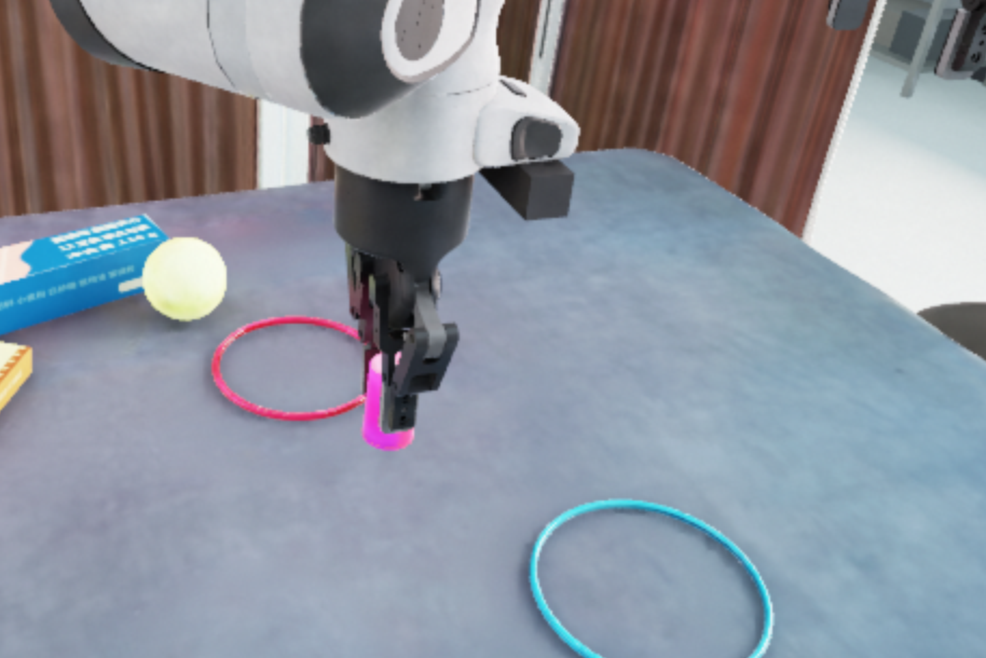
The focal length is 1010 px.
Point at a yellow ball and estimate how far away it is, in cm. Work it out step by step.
Position in the image: (169, 279)
Endpoints: (142, 278), (226, 278)
Span in the image = 226 - 142 = 84 px
Physical span: about 6.5 cm
Distance = focal length * physical span / span in the image = 1010 * 6.5 / 84 = 78.2 cm
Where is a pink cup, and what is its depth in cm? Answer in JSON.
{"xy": [382, 443], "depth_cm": 62.4}
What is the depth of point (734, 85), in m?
1.595
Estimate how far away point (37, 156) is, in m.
1.257
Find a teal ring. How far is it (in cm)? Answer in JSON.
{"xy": [600, 503], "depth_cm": 66.6}
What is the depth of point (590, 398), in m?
0.773
